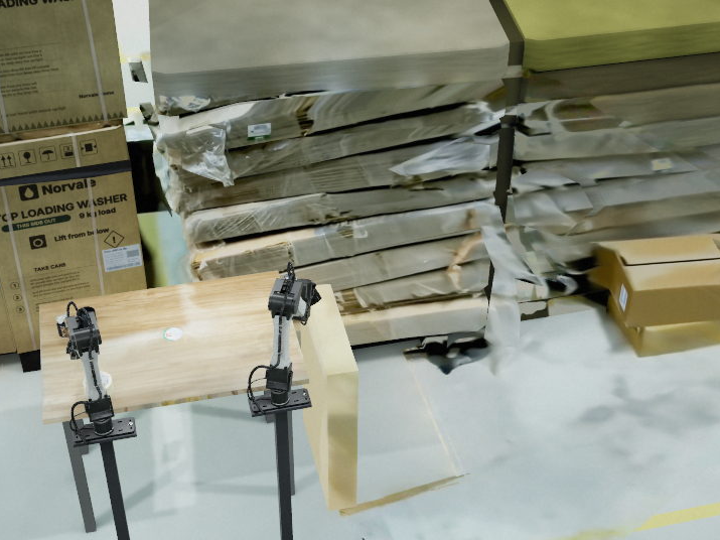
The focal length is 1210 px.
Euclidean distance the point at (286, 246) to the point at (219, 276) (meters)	0.31
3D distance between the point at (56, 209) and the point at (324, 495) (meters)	1.58
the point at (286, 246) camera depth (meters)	4.92
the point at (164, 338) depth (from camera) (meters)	4.42
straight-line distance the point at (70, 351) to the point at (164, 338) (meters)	0.45
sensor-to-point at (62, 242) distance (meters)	4.97
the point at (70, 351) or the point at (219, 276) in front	point at (70, 351)
